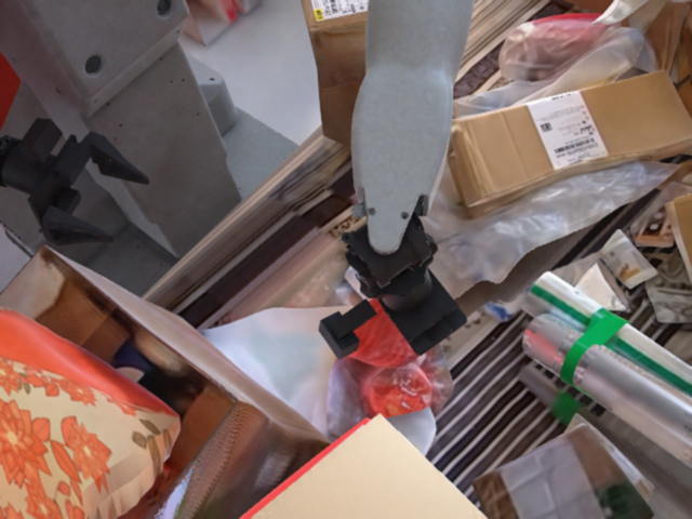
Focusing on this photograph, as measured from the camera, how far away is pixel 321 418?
3.341 feet

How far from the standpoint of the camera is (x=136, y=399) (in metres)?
0.721

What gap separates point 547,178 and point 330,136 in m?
0.368

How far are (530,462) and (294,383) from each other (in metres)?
0.374

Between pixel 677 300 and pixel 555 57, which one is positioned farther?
pixel 555 57

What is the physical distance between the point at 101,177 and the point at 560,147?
0.730 meters

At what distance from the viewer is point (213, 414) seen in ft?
2.627

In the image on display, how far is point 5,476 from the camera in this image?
0.549 m

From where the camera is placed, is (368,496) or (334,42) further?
(334,42)

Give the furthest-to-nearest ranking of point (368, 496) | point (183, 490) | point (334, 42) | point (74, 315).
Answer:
point (334, 42) > point (74, 315) > point (183, 490) > point (368, 496)

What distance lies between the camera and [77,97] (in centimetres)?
99.6

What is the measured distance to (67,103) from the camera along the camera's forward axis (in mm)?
1056

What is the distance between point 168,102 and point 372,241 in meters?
0.598

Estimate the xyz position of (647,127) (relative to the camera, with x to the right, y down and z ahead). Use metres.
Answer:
(0.401, -0.176, 1.042)

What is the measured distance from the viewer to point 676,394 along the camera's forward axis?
0.824m

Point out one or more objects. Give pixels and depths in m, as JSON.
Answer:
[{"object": "long brown box", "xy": [514, 150], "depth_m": 1.034}, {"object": "silver foil rolls", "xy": [616, 366], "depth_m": 0.876}, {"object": "translucent plastic bag", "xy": [535, 50], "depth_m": 1.187}]

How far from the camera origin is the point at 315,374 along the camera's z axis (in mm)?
1046

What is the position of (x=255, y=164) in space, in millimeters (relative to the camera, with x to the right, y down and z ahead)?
(-176, -184, 1525)
